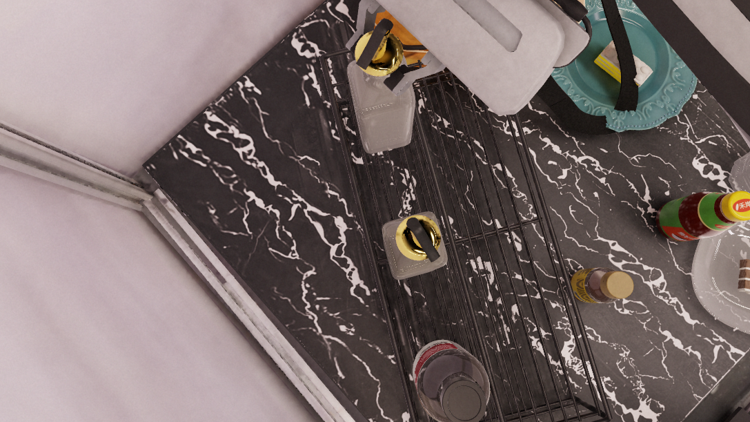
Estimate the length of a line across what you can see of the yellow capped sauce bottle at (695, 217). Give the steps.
Real size ≈ 5.0 cm
Endpoints: (689, 195), (701, 238)
Size in pixels = √((701 − 689)² + (238 − 195)²) = 45 px
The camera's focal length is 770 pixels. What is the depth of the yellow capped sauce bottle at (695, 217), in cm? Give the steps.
Depth = focal length × real size / size in pixels = 770 × 5.0 / 45 = 85.6 cm
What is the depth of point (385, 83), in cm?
57.4
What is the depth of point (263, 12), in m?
0.990
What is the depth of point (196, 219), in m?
1.014
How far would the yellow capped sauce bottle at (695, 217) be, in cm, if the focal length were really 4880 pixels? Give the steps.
Depth = focal length × real size / size in pixels = 4880 × 5.0 / 45 = 542.2 cm
